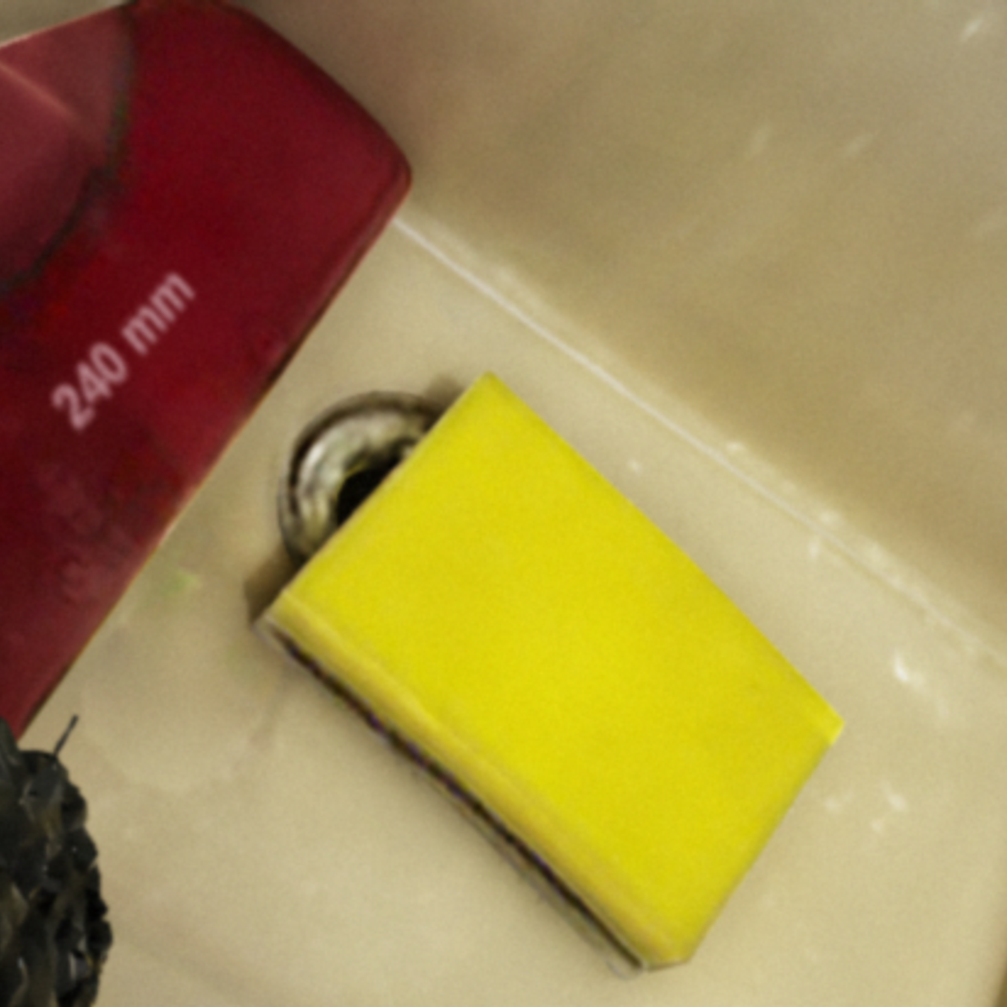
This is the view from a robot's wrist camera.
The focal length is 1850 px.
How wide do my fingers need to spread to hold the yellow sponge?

3 in.

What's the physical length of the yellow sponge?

5 in.

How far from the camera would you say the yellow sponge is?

16 in.

